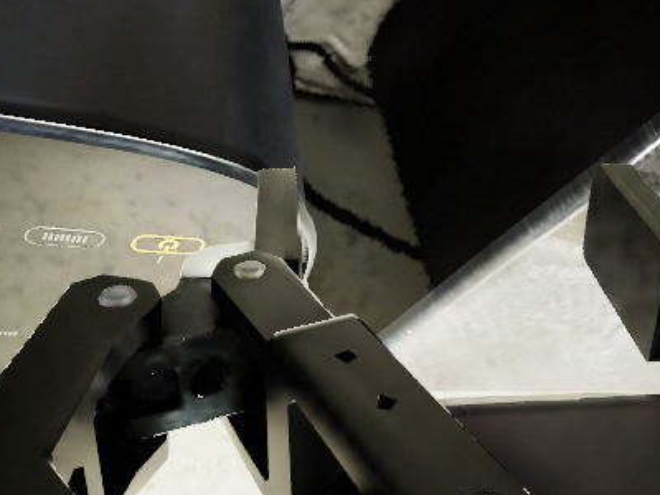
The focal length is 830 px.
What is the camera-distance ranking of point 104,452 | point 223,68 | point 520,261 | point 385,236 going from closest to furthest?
point 104,452
point 223,68
point 520,261
point 385,236

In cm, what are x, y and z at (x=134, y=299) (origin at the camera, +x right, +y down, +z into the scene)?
(-2.7, 0.7, 11.5)

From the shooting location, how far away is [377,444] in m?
0.08

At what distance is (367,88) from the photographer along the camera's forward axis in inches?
18.30

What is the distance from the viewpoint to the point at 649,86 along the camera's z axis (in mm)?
294

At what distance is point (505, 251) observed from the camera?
35.6 centimetres

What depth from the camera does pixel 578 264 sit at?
0.37 metres

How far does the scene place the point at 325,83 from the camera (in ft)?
1.67

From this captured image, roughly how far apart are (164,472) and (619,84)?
0.32 meters

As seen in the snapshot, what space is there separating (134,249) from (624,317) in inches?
6.52

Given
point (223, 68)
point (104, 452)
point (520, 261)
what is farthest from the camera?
point (520, 261)

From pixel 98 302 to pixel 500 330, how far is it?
1.131ft

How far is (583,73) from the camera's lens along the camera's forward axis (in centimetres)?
32.2

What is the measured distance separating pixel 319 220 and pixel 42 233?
0.860 ft

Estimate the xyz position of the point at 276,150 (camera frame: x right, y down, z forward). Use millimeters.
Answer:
(-17, -31, 265)

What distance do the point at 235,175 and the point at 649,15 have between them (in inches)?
6.50

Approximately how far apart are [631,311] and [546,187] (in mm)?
193

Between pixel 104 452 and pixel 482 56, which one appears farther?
pixel 482 56

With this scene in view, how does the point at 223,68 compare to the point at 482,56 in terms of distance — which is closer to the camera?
the point at 223,68

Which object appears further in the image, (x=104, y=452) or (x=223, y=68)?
(x=223, y=68)

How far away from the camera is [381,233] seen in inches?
17.31

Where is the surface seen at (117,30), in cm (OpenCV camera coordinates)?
(-6.1, -6.3, 23.7)

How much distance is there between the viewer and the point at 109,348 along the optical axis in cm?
10.6
